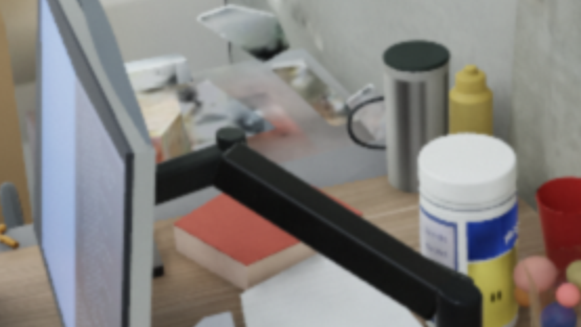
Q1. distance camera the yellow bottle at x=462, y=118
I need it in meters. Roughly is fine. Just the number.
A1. 2.3

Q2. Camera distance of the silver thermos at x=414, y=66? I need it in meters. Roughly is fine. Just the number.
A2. 2.3

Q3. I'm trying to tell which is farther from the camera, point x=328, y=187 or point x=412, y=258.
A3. point x=328, y=187

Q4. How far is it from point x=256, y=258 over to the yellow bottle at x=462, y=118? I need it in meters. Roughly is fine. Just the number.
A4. 0.3

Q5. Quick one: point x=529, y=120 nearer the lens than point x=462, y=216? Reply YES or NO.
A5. NO

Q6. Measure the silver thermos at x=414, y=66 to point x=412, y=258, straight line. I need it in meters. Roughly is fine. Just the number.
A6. 0.5

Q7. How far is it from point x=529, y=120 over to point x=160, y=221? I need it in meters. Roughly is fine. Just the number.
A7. 0.5

